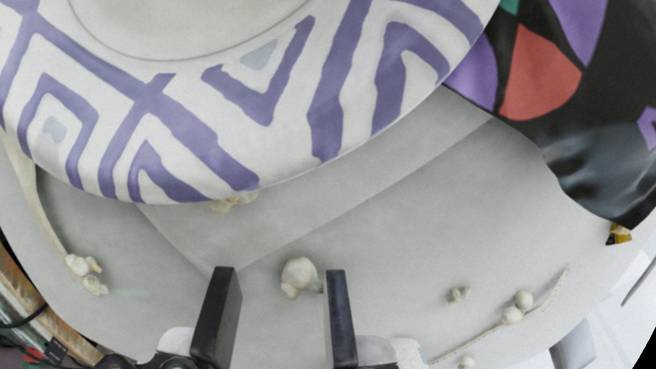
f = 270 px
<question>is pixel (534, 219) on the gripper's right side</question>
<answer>yes</answer>
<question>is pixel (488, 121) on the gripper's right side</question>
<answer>yes</answer>
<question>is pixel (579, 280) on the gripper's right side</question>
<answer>yes</answer>
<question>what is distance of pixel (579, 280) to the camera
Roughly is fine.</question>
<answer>5 inches</answer>
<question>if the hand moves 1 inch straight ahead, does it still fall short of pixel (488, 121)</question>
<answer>no</answer>
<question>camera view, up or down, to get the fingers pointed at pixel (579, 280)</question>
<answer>down</answer>
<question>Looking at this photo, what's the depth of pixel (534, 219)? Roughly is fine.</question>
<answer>4 inches</answer>
